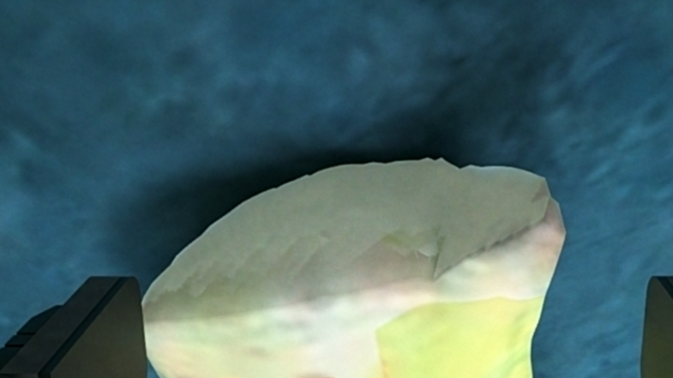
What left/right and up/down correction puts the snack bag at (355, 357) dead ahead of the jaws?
8mm left / 12mm down

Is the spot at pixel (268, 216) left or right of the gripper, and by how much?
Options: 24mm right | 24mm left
24mm left

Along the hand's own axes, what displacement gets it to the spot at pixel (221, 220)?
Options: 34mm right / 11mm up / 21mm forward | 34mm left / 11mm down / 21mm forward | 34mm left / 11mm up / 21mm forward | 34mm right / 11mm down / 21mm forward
34mm left / 11mm up / 21mm forward

